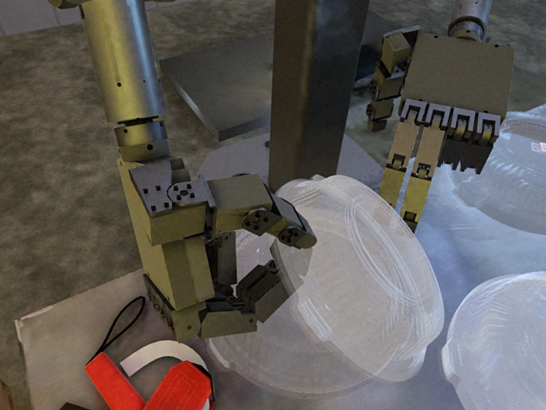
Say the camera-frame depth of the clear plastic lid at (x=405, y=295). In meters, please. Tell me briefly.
0.421 meters, roughly.

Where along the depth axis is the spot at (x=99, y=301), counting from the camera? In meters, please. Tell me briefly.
Around 0.542 meters.

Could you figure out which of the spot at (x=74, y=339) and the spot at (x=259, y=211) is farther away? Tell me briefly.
The spot at (x=74, y=339) is the more distant one.

